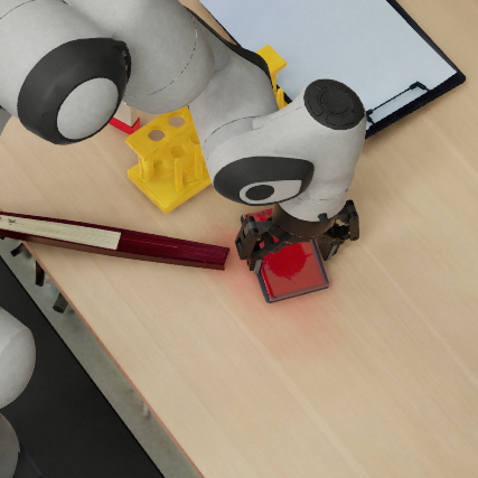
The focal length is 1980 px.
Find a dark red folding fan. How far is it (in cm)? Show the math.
Position in the image: (62, 235)
Endpoints: (111, 256), (116, 227)
Size in the image = √((116 − 111)² + (256 − 227)²) = 29 px
True size ≈ 3.6 cm
Depth = focal length × true size / size in the image = 1980 × 3.6 / 29 = 245.8 cm
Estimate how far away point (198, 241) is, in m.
2.45
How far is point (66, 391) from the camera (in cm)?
291.4
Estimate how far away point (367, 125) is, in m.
2.53
